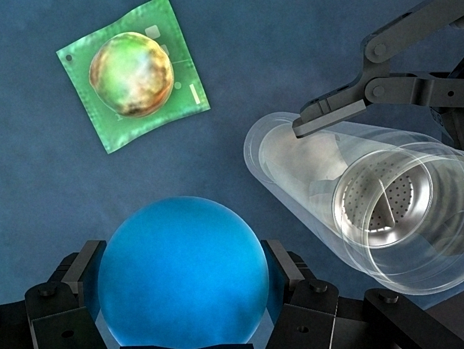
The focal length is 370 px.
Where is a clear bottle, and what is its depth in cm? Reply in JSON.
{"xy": [347, 177], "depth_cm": 14.5}
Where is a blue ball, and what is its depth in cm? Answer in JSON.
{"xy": [161, 251], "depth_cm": 11.3}
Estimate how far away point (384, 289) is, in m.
0.107
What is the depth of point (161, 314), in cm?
11.0
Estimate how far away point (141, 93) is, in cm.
25.1
